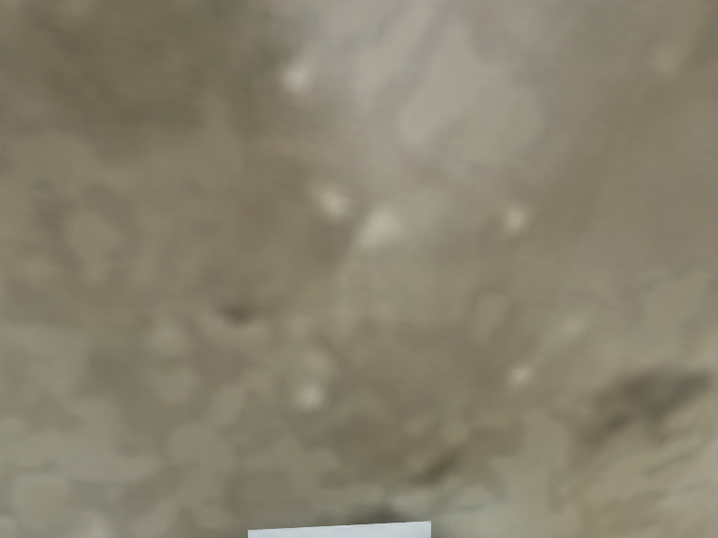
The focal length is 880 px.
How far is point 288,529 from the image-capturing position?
9.5 cm

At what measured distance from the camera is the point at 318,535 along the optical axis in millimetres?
95

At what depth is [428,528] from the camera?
95mm

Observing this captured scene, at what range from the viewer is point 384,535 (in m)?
0.096

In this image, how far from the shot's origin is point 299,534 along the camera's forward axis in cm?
9.5

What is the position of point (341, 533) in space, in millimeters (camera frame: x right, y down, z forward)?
(-2, 28, 95)

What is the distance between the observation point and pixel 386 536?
0.096 metres

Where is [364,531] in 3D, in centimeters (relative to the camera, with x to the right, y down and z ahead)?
(0.1, 2.8, 9.5)

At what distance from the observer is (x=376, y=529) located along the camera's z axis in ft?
0.313

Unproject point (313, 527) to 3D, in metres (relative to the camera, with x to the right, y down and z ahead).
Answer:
(-0.005, 0.028, 0.095)

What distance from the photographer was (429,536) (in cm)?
9.6

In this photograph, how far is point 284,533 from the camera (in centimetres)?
9.5
